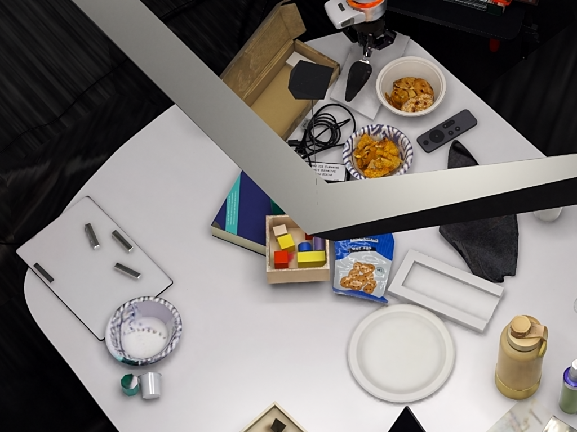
How far off is the point at x=126, y=403 from whoever took this picture? Reply in plain English.
It's roughly 4.17 meters from the lens.

Which of the two, the patterned bowl near x=401, y=144 or the point at x=5, y=77, is further from the camera? Reply in plain English.
That would be the point at x=5, y=77.

The white rectangular container near x=421, y=286 and the white plate near x=383, y=362: distance? Reply in plain English.
~0.19 meters

